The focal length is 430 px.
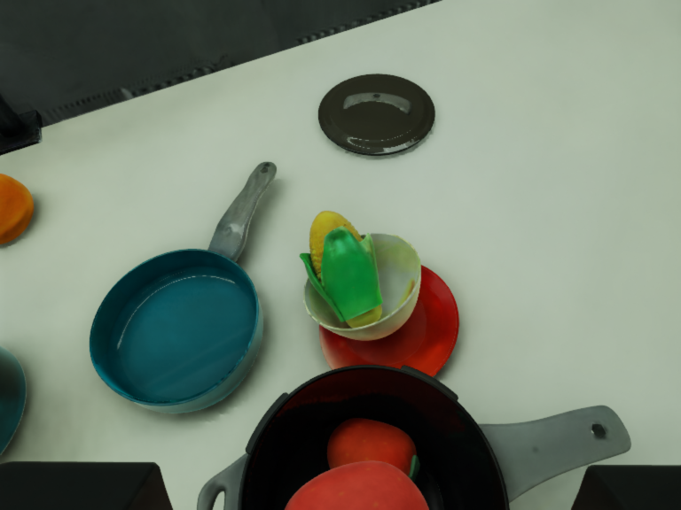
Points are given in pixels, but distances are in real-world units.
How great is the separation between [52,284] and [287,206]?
0.198 m

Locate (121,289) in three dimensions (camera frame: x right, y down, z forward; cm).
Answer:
(-16.0, 2.5, 31.3)

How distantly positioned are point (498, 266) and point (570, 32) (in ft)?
1.049

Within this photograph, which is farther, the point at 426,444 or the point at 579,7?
the point at 579,7

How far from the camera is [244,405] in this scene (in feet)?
0.940

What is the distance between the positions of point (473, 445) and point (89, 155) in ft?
1.370

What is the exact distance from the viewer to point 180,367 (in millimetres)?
300

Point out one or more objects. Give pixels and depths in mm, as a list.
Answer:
- teal frying pan (170, 341): 310 mm
- dark brown disc (403, 122): 399 mm

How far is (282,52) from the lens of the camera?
0.482m

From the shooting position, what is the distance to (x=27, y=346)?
31.7 cm

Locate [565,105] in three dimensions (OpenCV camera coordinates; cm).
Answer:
(21.7, -14.4, 41.4)

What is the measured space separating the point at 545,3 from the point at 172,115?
0.444 m

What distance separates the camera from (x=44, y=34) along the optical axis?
0.754m

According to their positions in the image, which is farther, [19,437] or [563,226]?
[563,226]

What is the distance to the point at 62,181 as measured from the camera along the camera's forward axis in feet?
1.312

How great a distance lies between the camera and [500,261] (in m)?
0.331

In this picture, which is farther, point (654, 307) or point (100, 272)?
point (100, 272)

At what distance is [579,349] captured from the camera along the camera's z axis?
0.962ft
